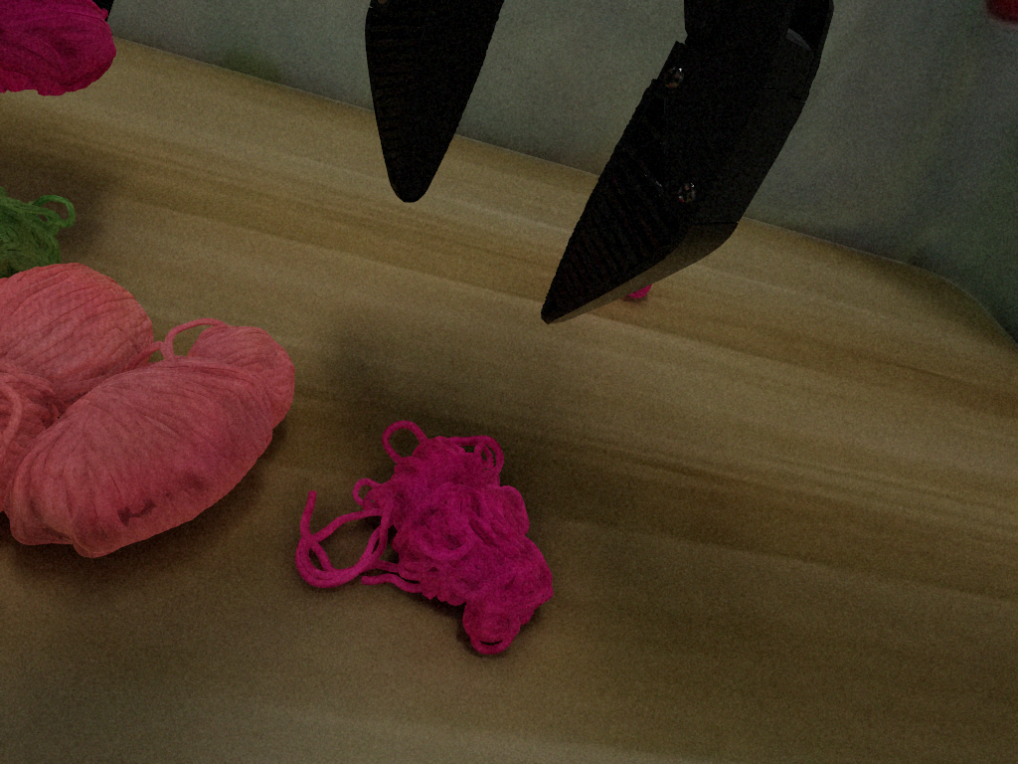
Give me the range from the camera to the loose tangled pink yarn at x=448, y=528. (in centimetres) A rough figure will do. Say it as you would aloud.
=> twenty centimetres
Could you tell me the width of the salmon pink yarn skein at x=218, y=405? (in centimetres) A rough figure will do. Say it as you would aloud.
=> five centimetres
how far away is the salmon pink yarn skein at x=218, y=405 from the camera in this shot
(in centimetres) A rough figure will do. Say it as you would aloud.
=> nineteen centimetres
